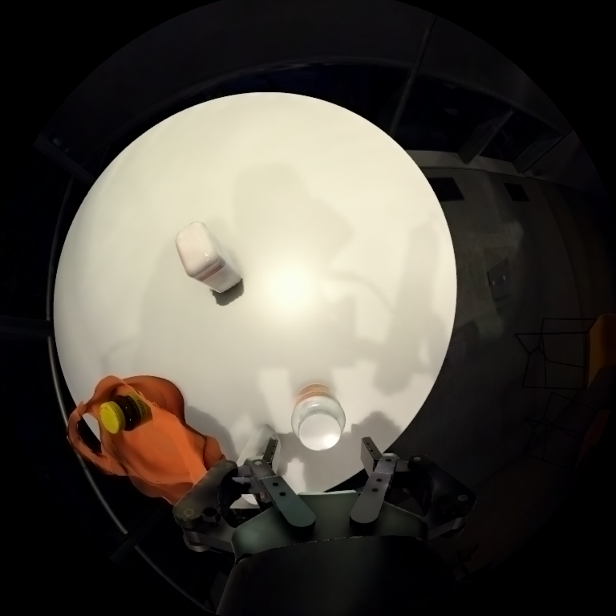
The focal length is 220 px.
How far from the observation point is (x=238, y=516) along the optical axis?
325 mm

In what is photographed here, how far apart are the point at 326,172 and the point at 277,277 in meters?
0.198

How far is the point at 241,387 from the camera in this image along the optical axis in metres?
0.276

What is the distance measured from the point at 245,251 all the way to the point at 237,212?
0.071 metres

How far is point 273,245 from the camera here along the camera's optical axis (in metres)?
0.300

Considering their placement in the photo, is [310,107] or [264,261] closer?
[264,261]

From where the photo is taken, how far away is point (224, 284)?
264 mm

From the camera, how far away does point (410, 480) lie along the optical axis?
97 mm

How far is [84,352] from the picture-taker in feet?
0.911

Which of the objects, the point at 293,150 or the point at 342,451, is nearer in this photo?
the point at 342,451

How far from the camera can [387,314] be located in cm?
28.8

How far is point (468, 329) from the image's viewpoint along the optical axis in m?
1.299

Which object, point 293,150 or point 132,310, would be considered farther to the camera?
point 293,150

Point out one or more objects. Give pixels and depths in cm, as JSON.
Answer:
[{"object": "white container", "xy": [198, 265], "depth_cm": 19.9}]

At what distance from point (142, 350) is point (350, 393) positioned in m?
0.327

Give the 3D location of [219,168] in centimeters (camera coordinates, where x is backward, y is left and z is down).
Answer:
(-31.9, 15.9, -25.0)

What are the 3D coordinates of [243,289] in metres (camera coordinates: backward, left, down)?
(-0.292, 0.088, -0.026)

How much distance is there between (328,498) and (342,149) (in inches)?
17.91
